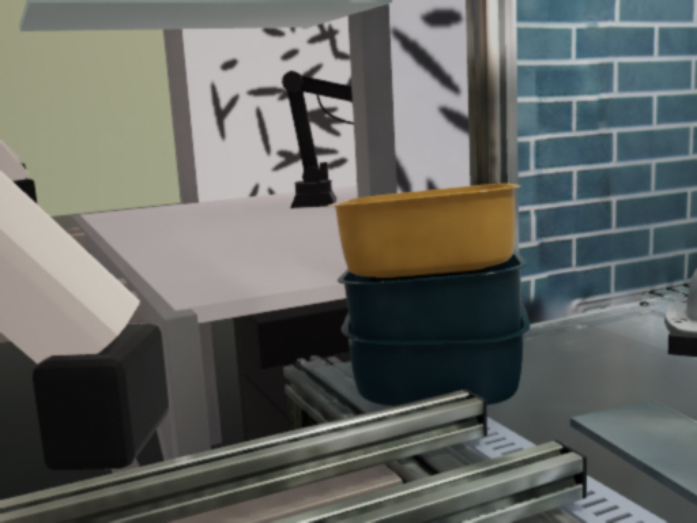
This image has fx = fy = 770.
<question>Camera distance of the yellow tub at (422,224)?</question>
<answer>61.5 cm</answer>
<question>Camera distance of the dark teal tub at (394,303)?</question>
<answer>62.8 cm</answer>
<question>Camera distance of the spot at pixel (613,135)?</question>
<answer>92.1 cm</answer>
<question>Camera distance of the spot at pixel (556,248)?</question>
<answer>91.3 cm</answer>
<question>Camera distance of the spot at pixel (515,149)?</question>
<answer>84.8 cm</answer>
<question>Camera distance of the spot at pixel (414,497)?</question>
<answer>46.5 cm</answer>
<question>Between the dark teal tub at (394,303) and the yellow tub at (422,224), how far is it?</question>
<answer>6.9 cm</answer>
